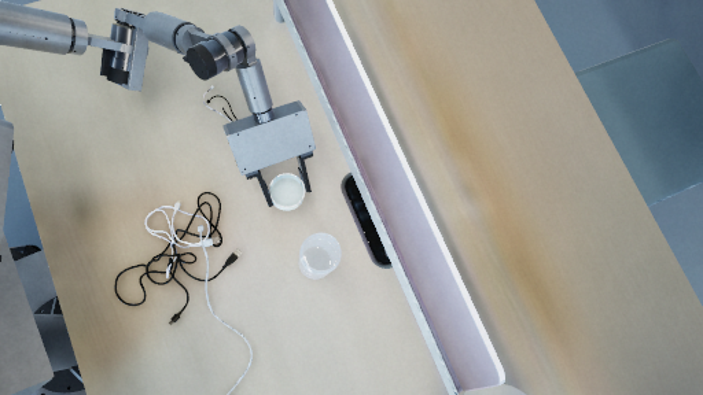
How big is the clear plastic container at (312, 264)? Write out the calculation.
True size ≈ 7.7 cm
Edge pixels: (299, 265), (338, 245)
Apparent size = √((338 − 299)² + (265 − 245)²) = 44 px
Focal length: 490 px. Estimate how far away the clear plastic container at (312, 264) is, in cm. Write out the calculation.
Distance = focal length × true size ÷ apparent size = 490 × 7.7 ÷ 44 = 85.8 cm
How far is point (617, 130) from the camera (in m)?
1.450
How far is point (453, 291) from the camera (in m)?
0.685
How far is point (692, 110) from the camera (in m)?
1.503
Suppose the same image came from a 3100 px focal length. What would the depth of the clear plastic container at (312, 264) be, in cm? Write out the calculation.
Distance = focal length × true size ÷ apparent size = 3100 × 7.7 ÷ 44 = 542.5 cm
